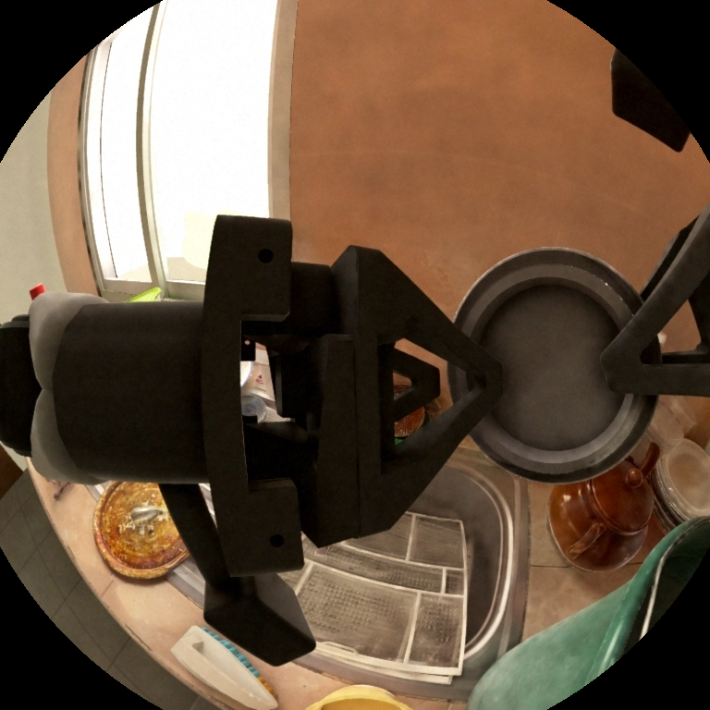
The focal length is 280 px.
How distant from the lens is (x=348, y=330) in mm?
61

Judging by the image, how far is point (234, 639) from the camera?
0.05m

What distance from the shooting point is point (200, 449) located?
55 millimetres

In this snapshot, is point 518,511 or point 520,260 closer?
point 520,260

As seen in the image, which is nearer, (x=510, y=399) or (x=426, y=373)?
(x=510, y=399)

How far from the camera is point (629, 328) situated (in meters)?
0.06

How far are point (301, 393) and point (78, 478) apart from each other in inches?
3.59

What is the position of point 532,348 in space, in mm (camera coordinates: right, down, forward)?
(74, -3, 100)

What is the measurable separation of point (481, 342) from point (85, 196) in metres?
1.62

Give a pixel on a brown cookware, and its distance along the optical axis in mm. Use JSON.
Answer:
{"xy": [626, 512], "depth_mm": 199}

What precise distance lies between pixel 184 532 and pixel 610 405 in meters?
0.16

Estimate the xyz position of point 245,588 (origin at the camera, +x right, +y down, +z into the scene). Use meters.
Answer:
(-0.035, 0.075, 0.062)

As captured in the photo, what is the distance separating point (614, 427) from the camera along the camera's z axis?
2.81 inches

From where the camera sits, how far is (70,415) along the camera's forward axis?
0.04 meters

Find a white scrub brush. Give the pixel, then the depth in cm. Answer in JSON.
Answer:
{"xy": [216, 638], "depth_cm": 18.1}

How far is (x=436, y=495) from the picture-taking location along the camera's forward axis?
50.1cm

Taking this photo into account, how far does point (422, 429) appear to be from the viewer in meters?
0.08

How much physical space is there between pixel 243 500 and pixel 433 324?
0.06 metres

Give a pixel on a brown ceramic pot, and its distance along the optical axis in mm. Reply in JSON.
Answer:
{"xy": [604, 544], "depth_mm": 199}

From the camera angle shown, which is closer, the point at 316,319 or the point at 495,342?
the point at 316,319
